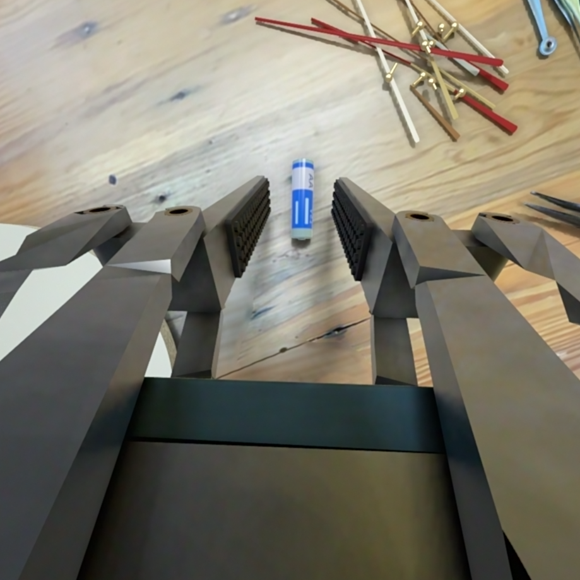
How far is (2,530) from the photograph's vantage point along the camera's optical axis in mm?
11

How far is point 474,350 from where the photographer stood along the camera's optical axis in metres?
0.018

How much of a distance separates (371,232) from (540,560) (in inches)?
2.28

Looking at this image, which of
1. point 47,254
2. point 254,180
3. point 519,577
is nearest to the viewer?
point 519,577

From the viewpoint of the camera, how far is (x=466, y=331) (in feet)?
0.063

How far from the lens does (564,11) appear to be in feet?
0.346

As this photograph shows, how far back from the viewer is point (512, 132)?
0.399 ft

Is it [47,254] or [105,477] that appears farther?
[47,254]

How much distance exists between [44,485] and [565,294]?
0.051m

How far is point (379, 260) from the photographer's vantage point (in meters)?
0.053

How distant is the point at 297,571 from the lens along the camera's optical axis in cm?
1.3

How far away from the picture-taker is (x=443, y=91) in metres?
0.117

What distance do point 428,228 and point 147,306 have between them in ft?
0.156

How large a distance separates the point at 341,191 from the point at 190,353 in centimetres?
9.0

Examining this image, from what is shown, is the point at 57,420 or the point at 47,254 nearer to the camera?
the point at 57,420

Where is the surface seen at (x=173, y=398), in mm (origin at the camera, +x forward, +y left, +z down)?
(20, 10, 9)

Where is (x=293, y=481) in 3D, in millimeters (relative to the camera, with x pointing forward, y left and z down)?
(15, 0, 13)

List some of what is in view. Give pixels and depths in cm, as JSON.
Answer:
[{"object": "blue battery", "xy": [299, 216], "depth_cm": 13.1}]
